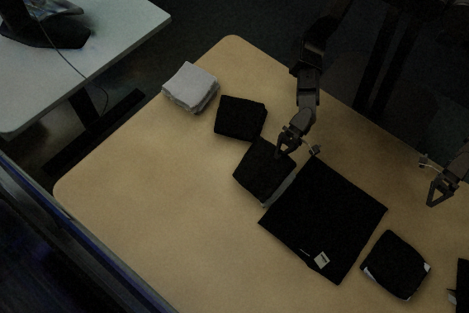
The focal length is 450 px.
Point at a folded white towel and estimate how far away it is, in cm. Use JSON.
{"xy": [198, 82], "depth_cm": 165.8}
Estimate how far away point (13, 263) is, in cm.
129.8
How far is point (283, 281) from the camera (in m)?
1.347
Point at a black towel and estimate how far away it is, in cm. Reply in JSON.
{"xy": [334, 231], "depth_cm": 143.9}
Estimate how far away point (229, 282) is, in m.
1.335
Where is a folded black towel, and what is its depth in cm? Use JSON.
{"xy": [266, 180], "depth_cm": 146.2}
